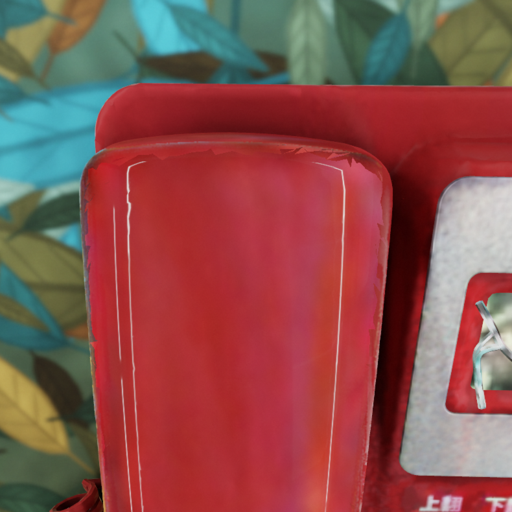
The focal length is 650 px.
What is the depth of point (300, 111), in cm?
12.5
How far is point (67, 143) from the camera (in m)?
0.177
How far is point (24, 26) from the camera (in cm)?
16.9
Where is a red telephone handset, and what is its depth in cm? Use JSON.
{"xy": [269, 355], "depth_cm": 10.0}
